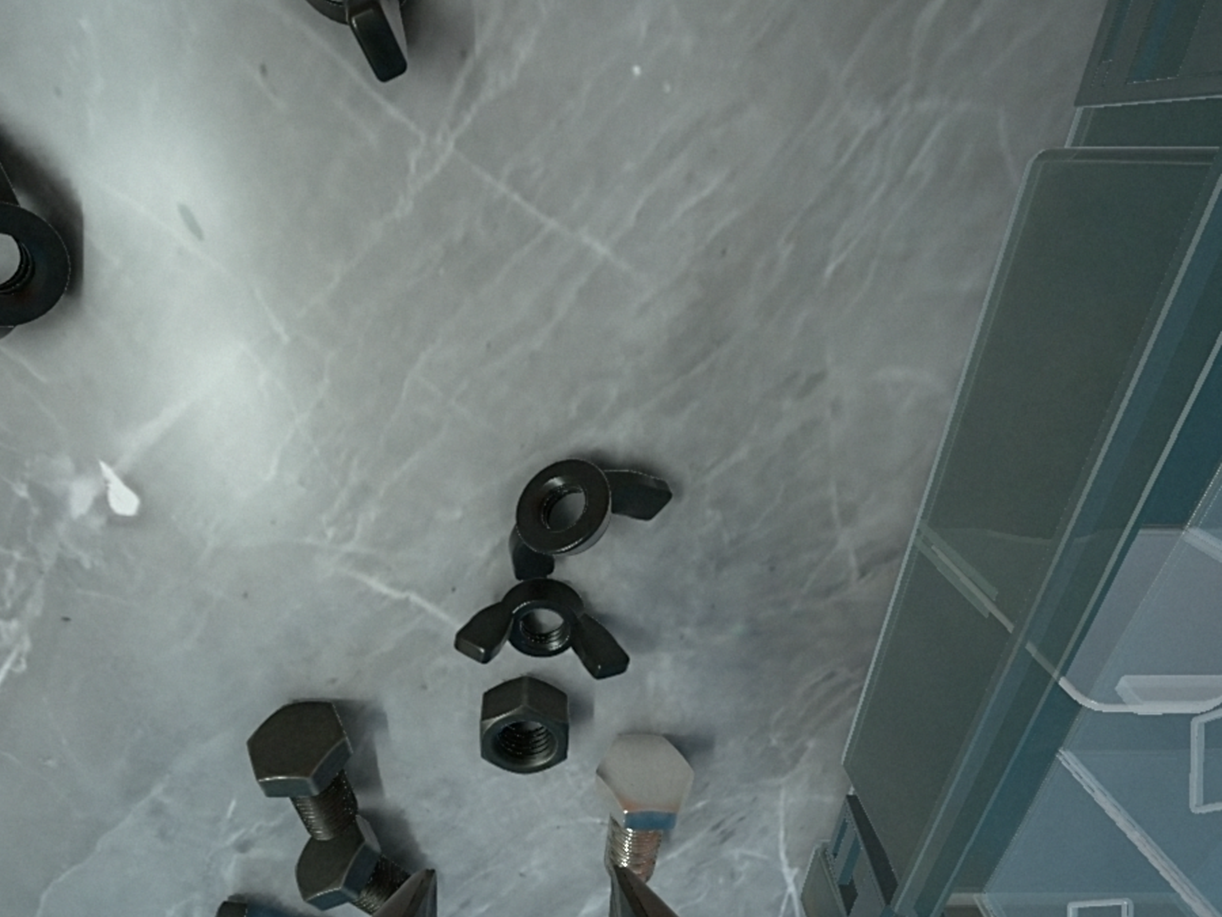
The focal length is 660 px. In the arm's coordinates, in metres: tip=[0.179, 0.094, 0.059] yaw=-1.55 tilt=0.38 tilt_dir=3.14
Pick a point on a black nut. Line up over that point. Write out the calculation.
Black nut: pixel (498, 742)
Spot straight below the gripper: (526, 716)
Error right in the image ≈ -0.007 m
Error up in the image ≈ -0.012 m
Image right, in the arm's axes = (cos(yaw), sin(yaw)) = (cos(-1.55), sin(-1.55)) = (0.021, -1.000)
Image up, in the arm's axes = (-sin(yaw), cos(yaw)) = (1.000, 0.021)
Move = error right × image right + error up × image up = -0.007 × (0.021, -1.000) + (-0.012) × (1.000, 0.021) = (-0.012, 0.007) m
Target = tip + move = (0.179, 0.094) + (-0.012, 0.007) = (0.167, 0.101) m
Distance to move = √((-0.012)² + 0.007²) = 0.014 m
Lined up before moving (within 0.02 m)? 0.014 < 0.02, so yes
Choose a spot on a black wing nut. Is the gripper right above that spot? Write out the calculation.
Black wing nut: pixel (522, 597)
Spot straight below the gripper: (526, 716)
Error right in the image ≈ -0.001 m
Error up in the image ≈ 0.032 m
Image right, in the arm's axes = (cos(yaw), sin(yaw)) = (cos(-1.55), sin(-1.55)) = (0.021, -1.000)
Image up, in the arm's axes = (-sin(yaw), cos(yaw)) = (1.000, 0.021)
Move = error right × image right + error up × image up = -0.001 × (0.021, -1.000) + 0.032 × (1.000, 0.021) = (0.032, 0.002) m
Target = tip + move = (0.179, 0.094) + (0.032, 0.002) = (0.211, 0.096) m
Distance to move = √(0.032² + 0.002²) = 0.032 m
Lined up (within 0.02 m)? 0.032 ≥ 0.02, so no
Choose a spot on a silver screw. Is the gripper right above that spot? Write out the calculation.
Silver screw: pixel (638, 814)
Spot straight below the gripper: (526, 716)
Error right in the image ≈ 0.029 m
Error up in the image ≈ -0.024 m
Image right, in the arm's axes = (cos(yaw), sin(yaw)) = (cos(-1.55), sin(-1.55)) = (0.021, -1.000)
Image up, in the arm's axes = (-sin(yaw), cos(yaw)) = (1.000, 0.021)
Move = error right × image right + error up × image up = 0.029 × (0.021, -1.000) + (-0.024) × (1.000, 0.021) = (-0.023, -0.030) m
Target = tip + move = (0.179, 0.094) + (-0.023, -0.030) = (0.156, 0.064) m
Distance to move = √((-0.023)² + (-0.030)²) = 0.038 m
Lined up (within 0.02 m)? 0.038 ≥ 0.02, so no
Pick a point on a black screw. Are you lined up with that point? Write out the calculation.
Black screw: pixel (312, 776)
Spot straight below the gripper: (526, 716)
Error right in the image ≈ -0.054 m
Error up in the image ≈ -0.011 m
Image right, in the arm's axes = (cos(yaw), sin(yaw)) = (cos(-1.55), sin(-1.55)) = (0.021, -1.000)
Image up, in the arm's axes = (-sin(yaw), cos(yaw)) = (1.000, 0.021)
Move = error right × image right + error up × image up = -0.054 × (0.021, -1.000) + (-0.011) × (1.000, 0.021) = (-0.012, 0.054) m
Target = tip + move = (0.179, 0.094) + (-0.012, 0.054) = (0.167, 0.148) m
Distance to move = √((-0.012)² + 0.054²) = 0.055 m
Lined up (within 0.02 m)? 0.055 ≥ 0.02, so no
